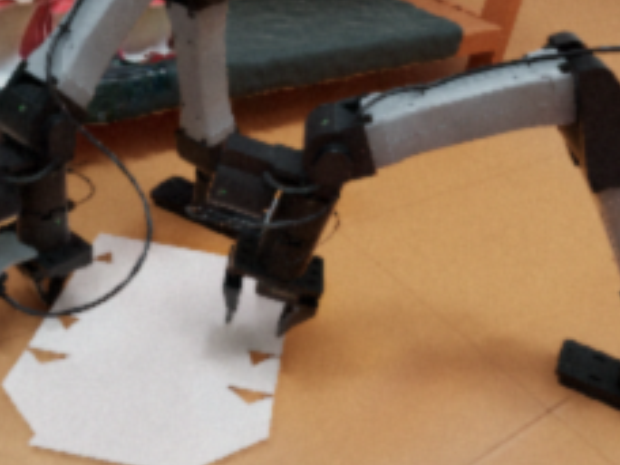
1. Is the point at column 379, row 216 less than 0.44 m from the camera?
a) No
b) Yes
a
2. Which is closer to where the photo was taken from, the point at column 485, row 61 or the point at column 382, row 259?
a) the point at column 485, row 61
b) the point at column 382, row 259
b
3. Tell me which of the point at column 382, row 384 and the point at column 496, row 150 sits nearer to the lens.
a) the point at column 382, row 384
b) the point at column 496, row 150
a
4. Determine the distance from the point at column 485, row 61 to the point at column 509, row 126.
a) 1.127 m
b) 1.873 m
a
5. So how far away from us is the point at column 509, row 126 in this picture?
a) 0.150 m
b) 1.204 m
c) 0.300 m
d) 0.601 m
d
